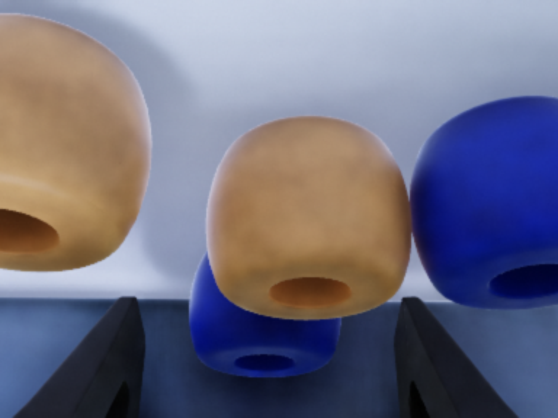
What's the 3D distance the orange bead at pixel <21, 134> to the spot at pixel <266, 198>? It's about 0.028 m.
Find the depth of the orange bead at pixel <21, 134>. Looks like 0.058 m.
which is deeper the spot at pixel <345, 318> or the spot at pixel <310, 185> The spot at pixel <345, 318>, I'd say.
